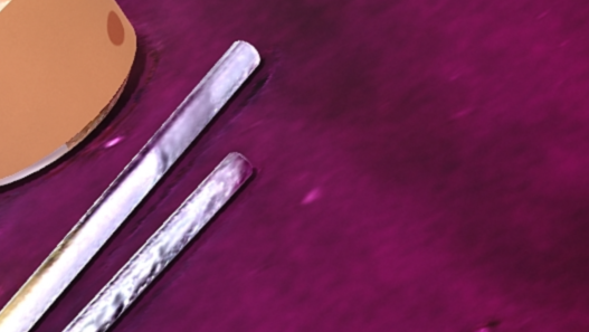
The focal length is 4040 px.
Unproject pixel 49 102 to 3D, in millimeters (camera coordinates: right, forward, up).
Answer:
(-76, 1251, 20)

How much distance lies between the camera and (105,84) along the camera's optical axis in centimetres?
126.3

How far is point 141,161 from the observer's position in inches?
47.99

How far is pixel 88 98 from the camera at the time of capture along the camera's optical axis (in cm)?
125.9

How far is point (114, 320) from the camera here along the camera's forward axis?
1.174 metres

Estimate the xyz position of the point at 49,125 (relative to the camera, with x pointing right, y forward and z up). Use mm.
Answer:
(-76, 1254, 12)

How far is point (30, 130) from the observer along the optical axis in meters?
1.253

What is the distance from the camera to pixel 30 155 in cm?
125.7

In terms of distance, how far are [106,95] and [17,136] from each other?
0.032m

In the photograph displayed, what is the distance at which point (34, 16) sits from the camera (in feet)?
4.075

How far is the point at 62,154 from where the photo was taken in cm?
126.6

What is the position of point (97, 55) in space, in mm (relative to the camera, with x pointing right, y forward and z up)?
(-61, 1261, 34)

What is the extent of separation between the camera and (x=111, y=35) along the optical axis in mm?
1268

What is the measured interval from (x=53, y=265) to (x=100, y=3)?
4.18 inches
